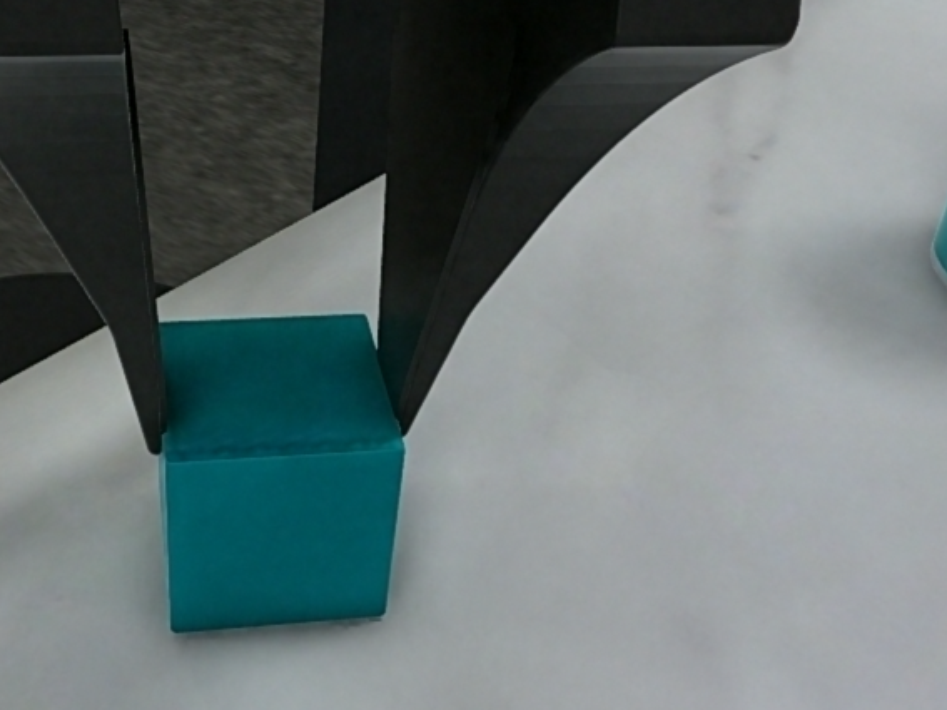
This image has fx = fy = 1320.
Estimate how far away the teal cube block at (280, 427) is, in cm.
24.2
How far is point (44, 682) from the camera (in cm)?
22.8
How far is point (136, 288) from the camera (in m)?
0.183
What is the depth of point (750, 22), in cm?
13.1
